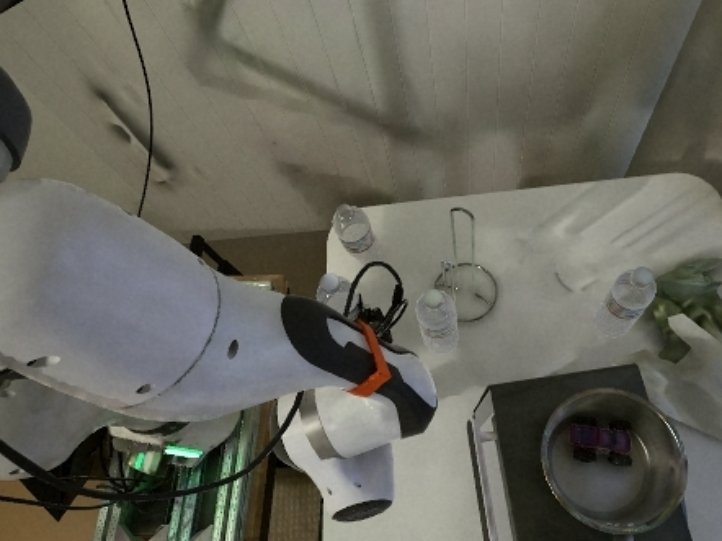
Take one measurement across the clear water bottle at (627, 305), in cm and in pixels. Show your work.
Real size ≈ 6.4 cm
Edge pixels: (608, 291), (640, 315)
Apparent size = √((640 - 608)² + (315 - 291)²) = 40 px
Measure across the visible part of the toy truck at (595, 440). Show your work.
Real size ≈ 7.5 cm
Edge pixels: (568, 438), (631, 444)
Apparent size = √((631 - 568)² + (444 - 438)²) = 63 px
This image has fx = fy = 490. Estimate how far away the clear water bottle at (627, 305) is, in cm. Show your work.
Depth = focal length · real size / apparent size = 490 · 6.4 / 40 = 78.4 cm
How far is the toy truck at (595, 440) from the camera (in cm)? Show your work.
Depth = focal length · real size / apparent size = 490 · 7.5 / 63 = 58.3 cm
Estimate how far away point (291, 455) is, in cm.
50.2
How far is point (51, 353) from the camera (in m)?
0.24
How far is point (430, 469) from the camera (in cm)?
81.9
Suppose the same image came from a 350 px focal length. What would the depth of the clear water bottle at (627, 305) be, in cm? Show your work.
Depth = focal length · real size / apparent size = 350 · 6.4 / 40 = 56.0 cm
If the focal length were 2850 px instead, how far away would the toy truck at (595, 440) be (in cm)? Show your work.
Depth = focal length · real size / apparent size = 2850 · 7.5 / 63 = 339.3 cm
